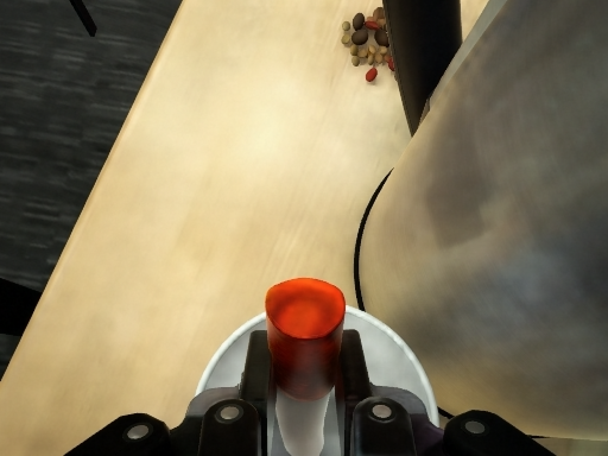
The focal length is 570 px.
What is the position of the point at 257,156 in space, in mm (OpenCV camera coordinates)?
(-25, -38, 302)

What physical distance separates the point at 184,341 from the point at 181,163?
0.301 feet

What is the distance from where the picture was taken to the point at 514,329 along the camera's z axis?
0.450 ft

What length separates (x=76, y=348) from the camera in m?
0.275

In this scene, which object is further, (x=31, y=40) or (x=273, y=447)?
(x=31, y=40)

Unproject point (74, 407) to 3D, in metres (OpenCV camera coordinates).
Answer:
(-0.107, 0.084, 0.268)

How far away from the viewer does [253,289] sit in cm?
28.3

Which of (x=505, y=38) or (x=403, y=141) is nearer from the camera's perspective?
(x=505, y=38)

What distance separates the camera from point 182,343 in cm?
27.6

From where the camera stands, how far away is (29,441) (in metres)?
0.264

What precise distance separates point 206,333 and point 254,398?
151 mm

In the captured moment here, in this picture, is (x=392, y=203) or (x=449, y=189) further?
(x=392, y=203)

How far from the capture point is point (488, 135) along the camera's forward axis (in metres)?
0.122

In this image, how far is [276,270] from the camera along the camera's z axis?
11.25 inches

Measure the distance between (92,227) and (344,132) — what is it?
139 millimetres

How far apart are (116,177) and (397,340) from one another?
181mm

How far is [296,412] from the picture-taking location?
6.90 inches
